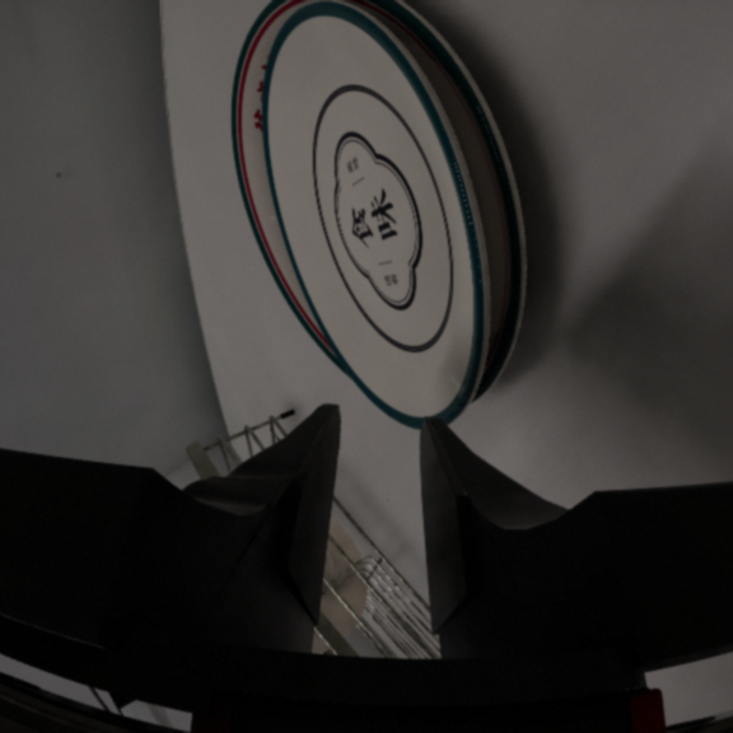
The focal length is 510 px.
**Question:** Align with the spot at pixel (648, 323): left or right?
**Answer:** right

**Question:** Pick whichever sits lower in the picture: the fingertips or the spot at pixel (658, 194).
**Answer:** the fingertips

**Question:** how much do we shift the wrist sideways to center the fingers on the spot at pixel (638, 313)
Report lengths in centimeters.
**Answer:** 8.1 centimeters right

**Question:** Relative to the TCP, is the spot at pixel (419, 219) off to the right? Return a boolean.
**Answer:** true

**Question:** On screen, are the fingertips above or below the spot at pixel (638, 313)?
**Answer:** below

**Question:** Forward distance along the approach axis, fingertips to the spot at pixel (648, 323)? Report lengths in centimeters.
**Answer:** 2.6 centimeters

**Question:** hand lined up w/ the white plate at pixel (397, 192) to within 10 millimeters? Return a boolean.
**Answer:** false

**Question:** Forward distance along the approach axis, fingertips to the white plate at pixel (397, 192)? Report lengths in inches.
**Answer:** 3.2 inches

